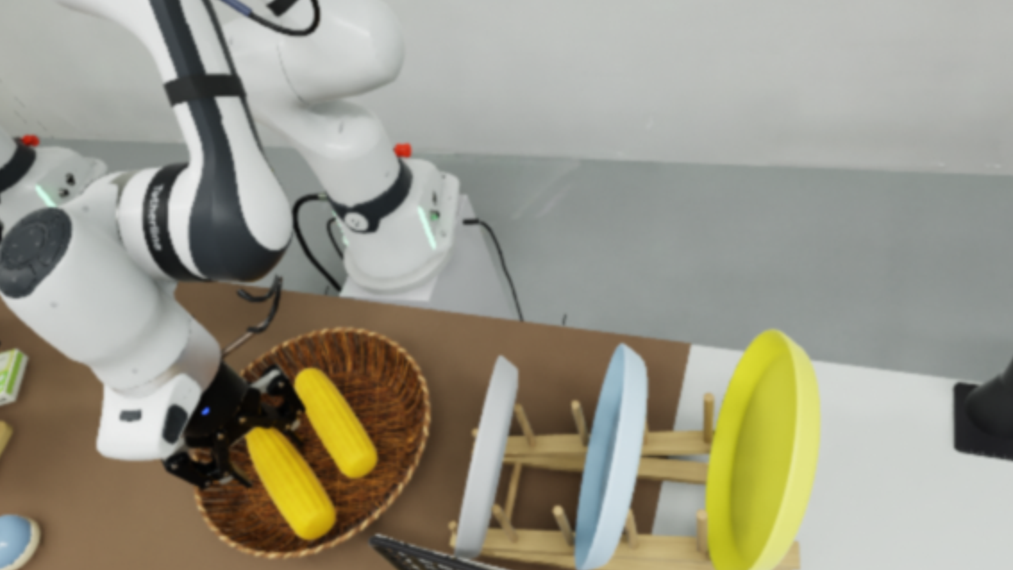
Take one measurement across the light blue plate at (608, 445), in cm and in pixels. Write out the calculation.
Real size ≈ 16.7 cm
Opposite edges: (590, 569), (634, 352)
Size in the image = √((634 - 590)² + (569 - 352)²) = 221 px
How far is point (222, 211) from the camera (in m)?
0.533
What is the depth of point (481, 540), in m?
0.578
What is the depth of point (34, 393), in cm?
98.1
